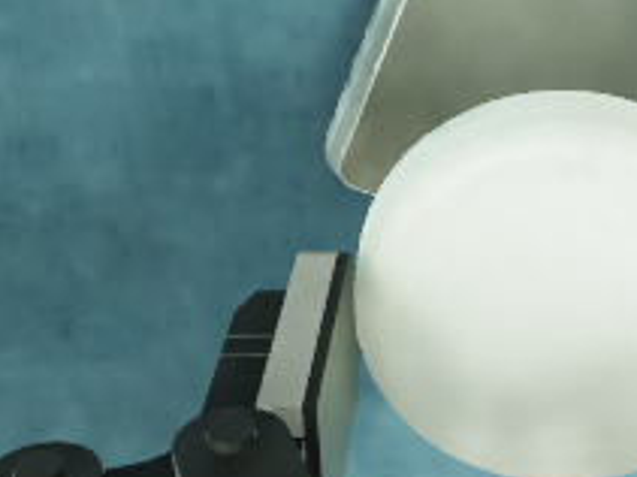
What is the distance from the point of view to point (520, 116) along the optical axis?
0.193 meters

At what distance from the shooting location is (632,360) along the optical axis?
20.1 cm

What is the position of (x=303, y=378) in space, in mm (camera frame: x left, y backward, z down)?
(2, -175, 15)

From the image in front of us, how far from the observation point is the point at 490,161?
190 millimetres

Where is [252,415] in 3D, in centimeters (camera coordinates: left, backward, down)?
(0.7, -16.8, 1.9)

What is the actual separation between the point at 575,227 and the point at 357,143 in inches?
3.13

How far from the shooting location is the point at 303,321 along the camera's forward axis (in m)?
0.186

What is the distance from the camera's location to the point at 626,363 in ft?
0.660

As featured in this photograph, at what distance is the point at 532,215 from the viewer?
19.3cm

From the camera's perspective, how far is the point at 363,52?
0.269m

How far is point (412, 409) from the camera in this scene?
0.687 ft

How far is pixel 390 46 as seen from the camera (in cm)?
25.8

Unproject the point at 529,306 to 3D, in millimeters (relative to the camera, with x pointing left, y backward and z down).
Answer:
(-27, -199, 9)
